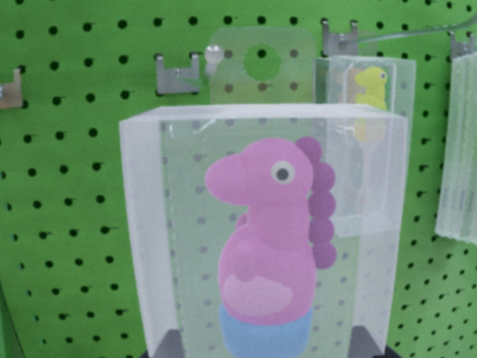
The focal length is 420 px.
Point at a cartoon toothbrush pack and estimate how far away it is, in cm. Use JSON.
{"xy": [270, 250], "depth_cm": 7.5}
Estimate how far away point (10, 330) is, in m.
0.295
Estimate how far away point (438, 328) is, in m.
0.429
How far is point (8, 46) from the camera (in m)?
0.246
